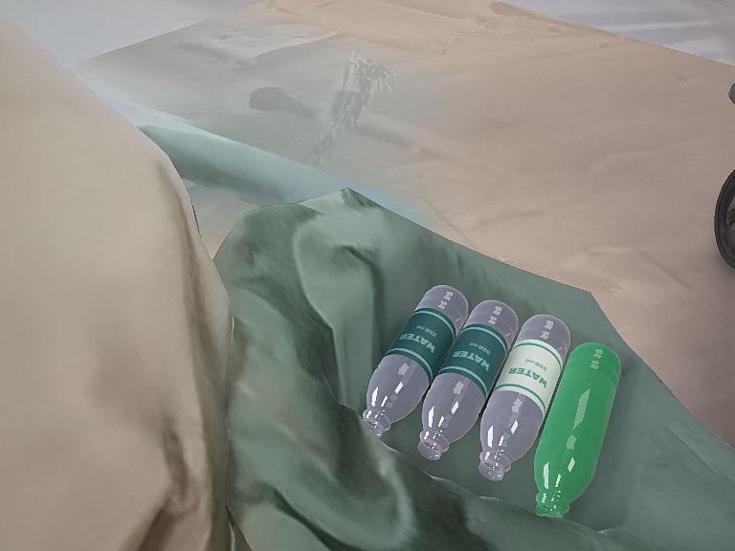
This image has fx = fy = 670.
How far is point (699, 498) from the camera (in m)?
0.518
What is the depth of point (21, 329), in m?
0.363
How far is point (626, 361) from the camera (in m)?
0.708
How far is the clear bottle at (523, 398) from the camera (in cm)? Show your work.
True span ≈ 5.0 cm
Opposite edges: (494, 387), (547, 407)
Span in the image = √((547 - 494)² + (407 - 387)²) = 57 px
Distance = focal length × true span / span in the image = 670 × 5.0 / 57 = 58.8 cm
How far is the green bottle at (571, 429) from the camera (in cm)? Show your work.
True span ≈ 5.1 cm
Opposite edges: (545, 422), (603, 438)
Span in the image = √((603 - 545)² + (438 - 422)²) = 60 px
Distance = focal length × true span / span in the image = 670 × 5.1 / 60 = 56.9 cm
